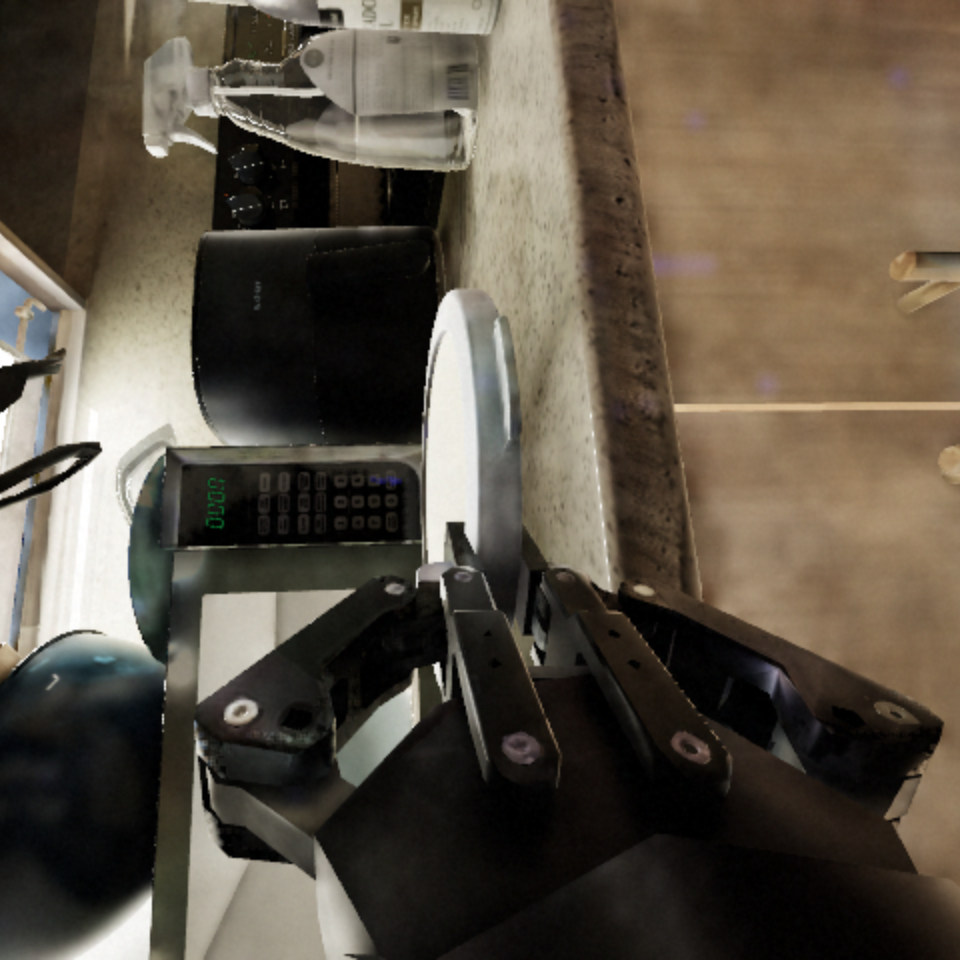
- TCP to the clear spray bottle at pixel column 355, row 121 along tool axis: 29 centimeters
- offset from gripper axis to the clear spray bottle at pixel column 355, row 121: Left by 6 centimeters, up by 23 centimeters
